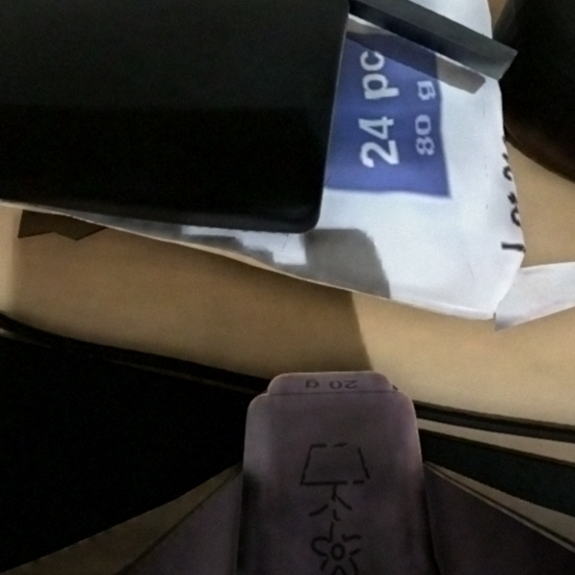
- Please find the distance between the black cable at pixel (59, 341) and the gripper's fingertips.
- 10.1 centimeters.
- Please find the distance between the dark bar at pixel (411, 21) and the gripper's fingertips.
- 16.7 centimeters.
